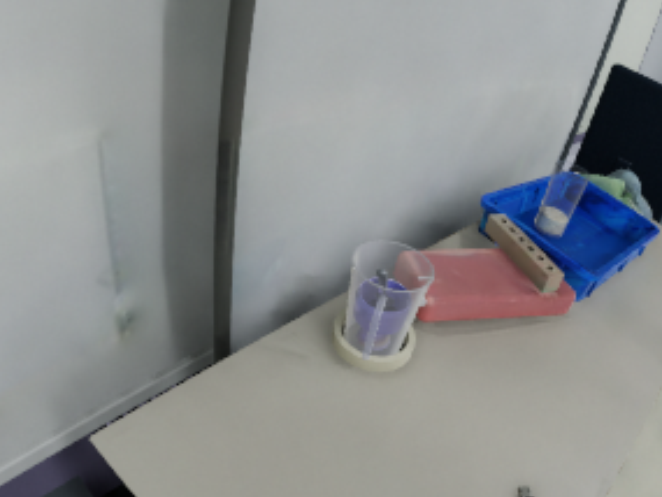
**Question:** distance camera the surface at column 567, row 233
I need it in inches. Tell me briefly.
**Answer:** 36.3 inches.

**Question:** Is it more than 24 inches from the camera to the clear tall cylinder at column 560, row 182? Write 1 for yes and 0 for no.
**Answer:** 1

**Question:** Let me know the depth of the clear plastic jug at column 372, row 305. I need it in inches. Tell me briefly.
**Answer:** 20.7 inches or so.

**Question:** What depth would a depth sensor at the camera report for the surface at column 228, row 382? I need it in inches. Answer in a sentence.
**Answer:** It's 20.6 inches away.

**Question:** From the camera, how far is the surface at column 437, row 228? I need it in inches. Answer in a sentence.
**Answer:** Its depth is about 41.0 inches.

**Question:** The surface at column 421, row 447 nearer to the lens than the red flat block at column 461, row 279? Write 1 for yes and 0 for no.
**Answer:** 1

